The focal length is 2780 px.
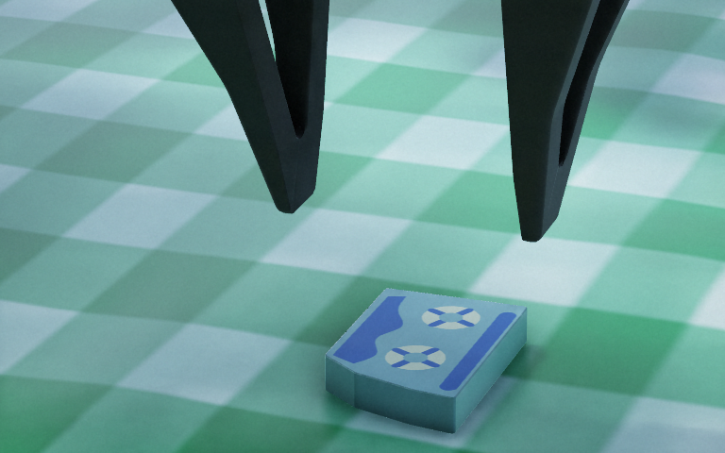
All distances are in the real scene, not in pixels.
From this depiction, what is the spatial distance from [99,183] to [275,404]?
0.139 m

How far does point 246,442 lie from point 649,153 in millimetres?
198

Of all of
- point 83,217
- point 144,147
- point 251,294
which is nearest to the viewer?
point 251,294

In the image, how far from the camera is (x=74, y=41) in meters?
0.791

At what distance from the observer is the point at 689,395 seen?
0.568 meters

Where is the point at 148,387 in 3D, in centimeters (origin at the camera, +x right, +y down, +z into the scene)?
(-4.4, 3.3, 56.9)

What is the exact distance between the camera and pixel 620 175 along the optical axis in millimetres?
693

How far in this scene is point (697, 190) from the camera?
68.3cm

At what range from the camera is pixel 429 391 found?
551 mm

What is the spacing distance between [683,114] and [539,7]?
233 millimetres

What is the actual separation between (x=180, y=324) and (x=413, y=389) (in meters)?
0.071

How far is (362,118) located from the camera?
0.731 meters

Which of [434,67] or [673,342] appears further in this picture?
[434,67]

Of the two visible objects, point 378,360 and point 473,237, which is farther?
point 473,237

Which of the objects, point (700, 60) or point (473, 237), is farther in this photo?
point (700, 60)

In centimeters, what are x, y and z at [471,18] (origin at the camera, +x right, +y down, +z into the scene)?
(3.2, -6.1, 81.9)

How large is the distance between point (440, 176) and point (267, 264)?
0.235 ft

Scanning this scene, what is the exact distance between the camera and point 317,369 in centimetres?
58.1

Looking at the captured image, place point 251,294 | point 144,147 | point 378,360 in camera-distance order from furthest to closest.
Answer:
point 144,147 → point 251,294 → point 378,360

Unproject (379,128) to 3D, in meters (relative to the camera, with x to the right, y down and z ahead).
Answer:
(0.004, -0.025, 0.723)

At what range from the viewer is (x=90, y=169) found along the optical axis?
694 millimetres

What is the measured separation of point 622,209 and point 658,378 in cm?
9.7

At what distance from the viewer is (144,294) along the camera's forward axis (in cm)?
61.9
